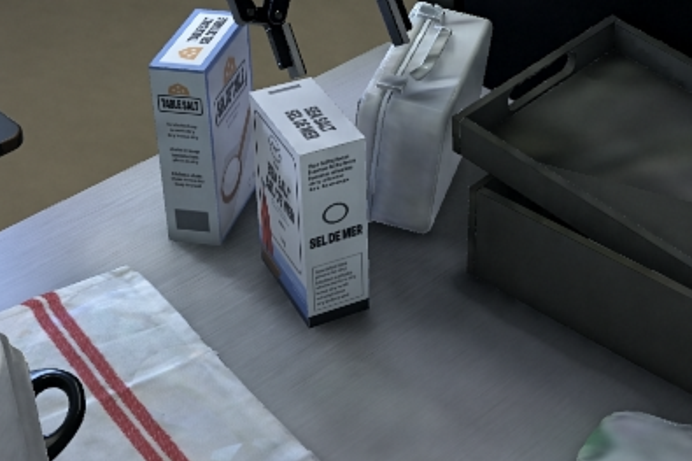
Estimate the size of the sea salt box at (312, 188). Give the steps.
Real span ≈ 18.8 cm
Edges: (304, 79), (323, 323)
Span in the image = √((323 - 304)² + (323 - 79)²) = 245 px
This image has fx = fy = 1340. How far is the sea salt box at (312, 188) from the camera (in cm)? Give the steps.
Depth = focal length · real span / span in the image = 1340 · 18.8 / 245 = 102.8 cm
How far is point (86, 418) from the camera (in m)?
0.942
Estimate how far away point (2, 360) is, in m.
0.586
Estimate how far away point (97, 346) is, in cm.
100.6
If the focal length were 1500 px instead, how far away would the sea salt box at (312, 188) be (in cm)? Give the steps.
Depth = focal length · real span / span in the image = 1500 · 18.8 / 245 = 115.1 cm
